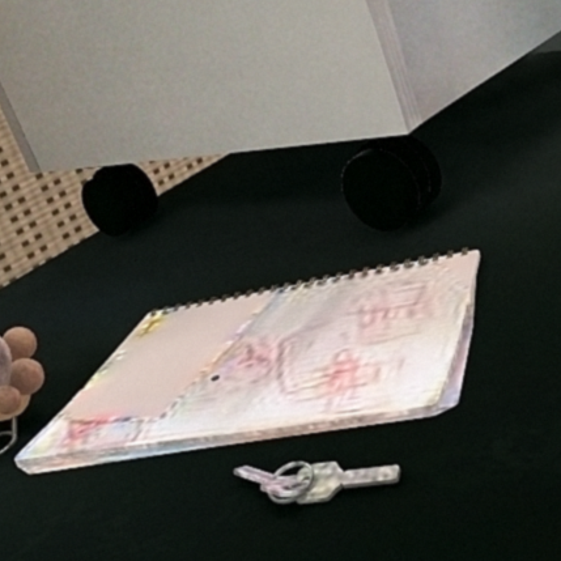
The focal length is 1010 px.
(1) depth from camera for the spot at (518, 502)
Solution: 33.1 centimetres
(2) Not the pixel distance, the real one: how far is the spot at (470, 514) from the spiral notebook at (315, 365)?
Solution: 14.4 centimetres
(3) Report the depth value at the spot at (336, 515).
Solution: 36.1 centimetres
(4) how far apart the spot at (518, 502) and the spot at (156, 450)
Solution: 18.1 centimetres
